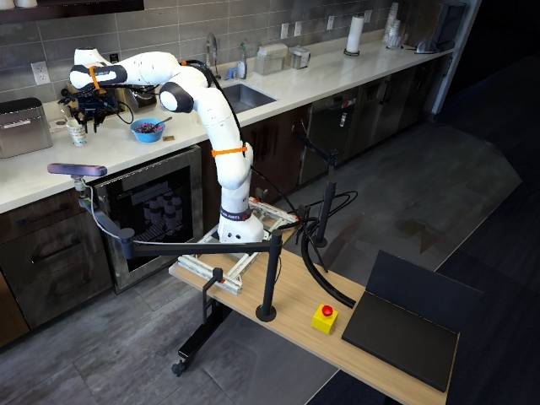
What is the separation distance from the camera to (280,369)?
2019mm

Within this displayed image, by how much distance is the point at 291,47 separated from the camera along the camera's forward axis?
316.0 cm

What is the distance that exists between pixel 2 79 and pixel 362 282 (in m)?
2.302

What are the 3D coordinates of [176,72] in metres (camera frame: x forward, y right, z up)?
(1.325, -0.318, 0.445)

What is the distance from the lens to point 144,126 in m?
2.086

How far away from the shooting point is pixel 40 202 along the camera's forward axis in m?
1.685

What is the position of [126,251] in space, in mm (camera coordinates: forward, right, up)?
(1099, -405, -137)

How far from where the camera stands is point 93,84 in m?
1.395

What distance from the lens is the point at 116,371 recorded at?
1939 millimetres

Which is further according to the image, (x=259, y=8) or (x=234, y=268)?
(x=259, y=8)

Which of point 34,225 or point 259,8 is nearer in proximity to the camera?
point 34,225

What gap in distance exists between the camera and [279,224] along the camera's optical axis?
176.6 cm

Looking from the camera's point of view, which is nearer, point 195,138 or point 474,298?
point 474,298

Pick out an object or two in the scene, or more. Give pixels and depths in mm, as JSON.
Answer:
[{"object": "laptop", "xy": [416, 358], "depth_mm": 1281}, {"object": "drawer", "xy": [56, 246], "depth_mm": 1848}]

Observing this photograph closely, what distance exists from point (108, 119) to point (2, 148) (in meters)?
0.567

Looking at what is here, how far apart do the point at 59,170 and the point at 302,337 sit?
0.948 metres

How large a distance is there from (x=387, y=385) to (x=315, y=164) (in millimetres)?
2208

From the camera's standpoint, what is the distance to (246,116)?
2.380 m
